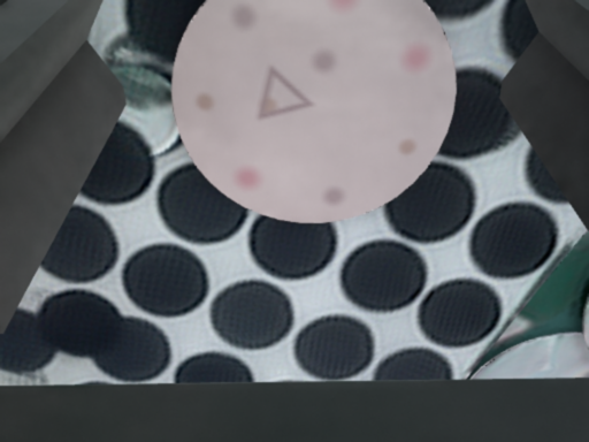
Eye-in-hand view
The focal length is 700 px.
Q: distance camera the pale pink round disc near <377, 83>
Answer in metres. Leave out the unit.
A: 0.122
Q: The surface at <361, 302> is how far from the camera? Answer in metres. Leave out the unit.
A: 0.149
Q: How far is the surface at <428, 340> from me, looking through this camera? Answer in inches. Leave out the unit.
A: 6.1
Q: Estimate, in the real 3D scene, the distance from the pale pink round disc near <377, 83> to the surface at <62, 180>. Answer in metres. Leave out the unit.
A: 0.060
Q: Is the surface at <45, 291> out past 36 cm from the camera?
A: no
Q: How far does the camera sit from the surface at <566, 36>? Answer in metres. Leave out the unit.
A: 0.087
